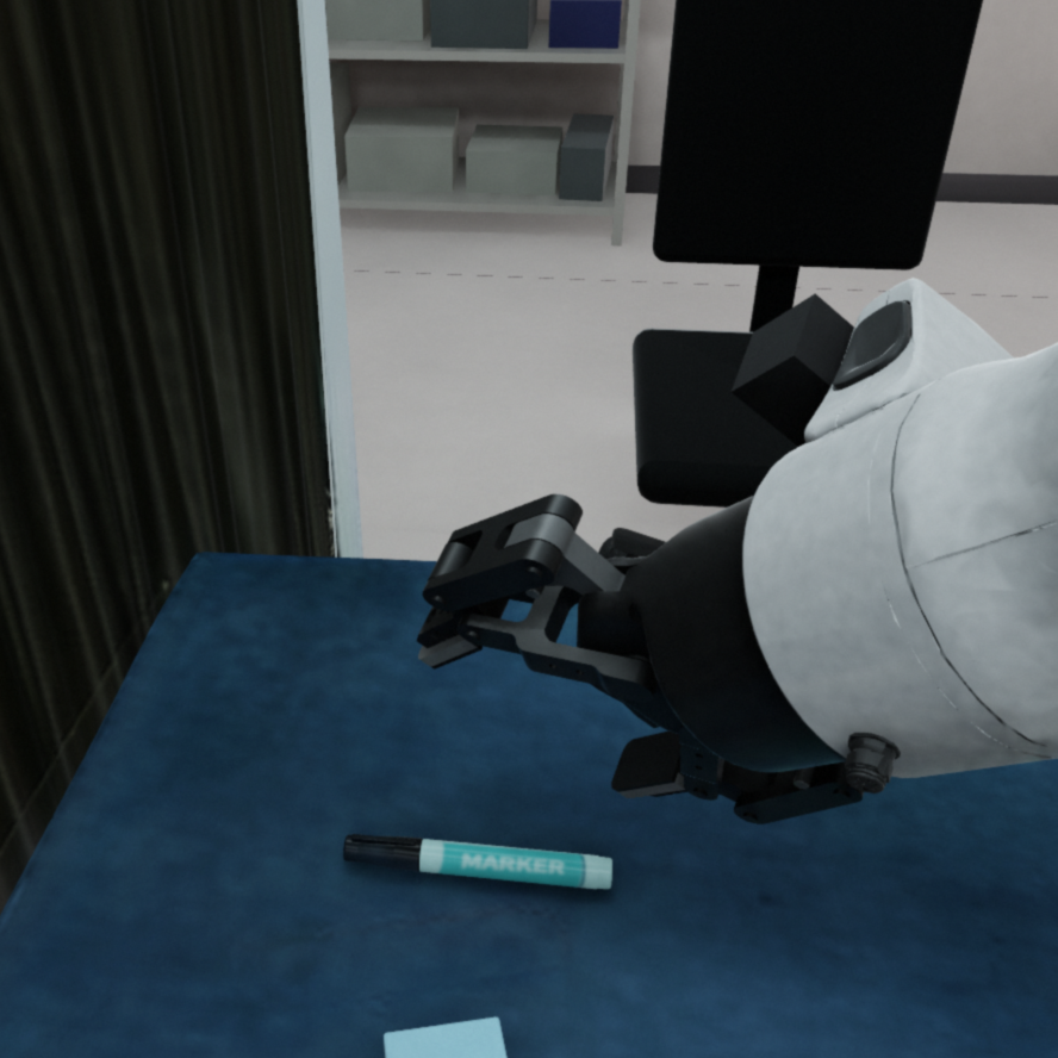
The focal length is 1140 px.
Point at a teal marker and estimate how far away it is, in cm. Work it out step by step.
Location: (565, 869)
Edge pixels: (419, 854), (612, 873)
Size in the image = sqrt((612 - 419)**2 + (873 - 854)**2) = 194 px
Actual size ~ 10.1 cm
Distance = focal length * actual size / size in the image = 1140 * 10.1 / 194 = 59.4 cm
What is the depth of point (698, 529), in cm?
31.3
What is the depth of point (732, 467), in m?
1.43
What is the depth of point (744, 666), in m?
0.28
